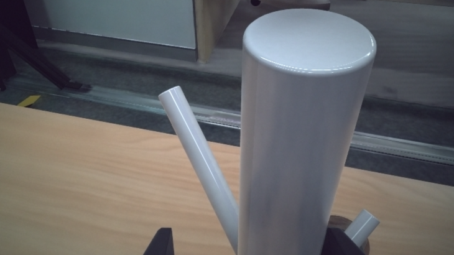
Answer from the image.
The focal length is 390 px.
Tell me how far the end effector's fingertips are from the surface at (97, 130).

About 13.8 inches from the surface at (97, 130).

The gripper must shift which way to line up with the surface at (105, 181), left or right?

Looks like left.

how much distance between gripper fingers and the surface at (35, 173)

That's about 13.1 inches.

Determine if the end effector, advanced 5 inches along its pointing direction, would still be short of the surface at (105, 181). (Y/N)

Y

